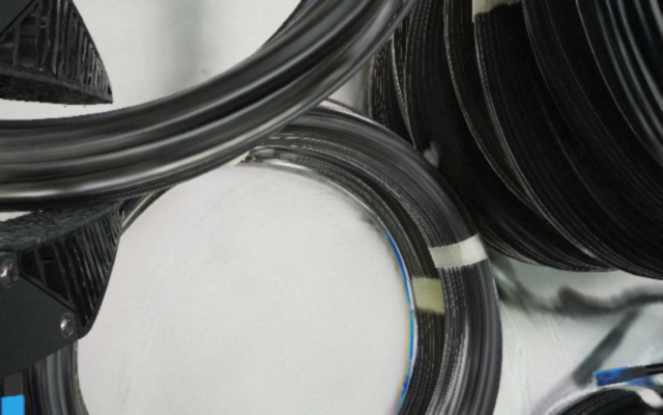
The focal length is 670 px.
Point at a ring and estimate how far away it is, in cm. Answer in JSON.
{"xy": [544, 148], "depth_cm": 30.7}
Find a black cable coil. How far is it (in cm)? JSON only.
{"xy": [103, 171], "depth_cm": 16.2}
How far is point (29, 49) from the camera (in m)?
0.143
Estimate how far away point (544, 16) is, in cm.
28.9
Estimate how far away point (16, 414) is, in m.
0.310
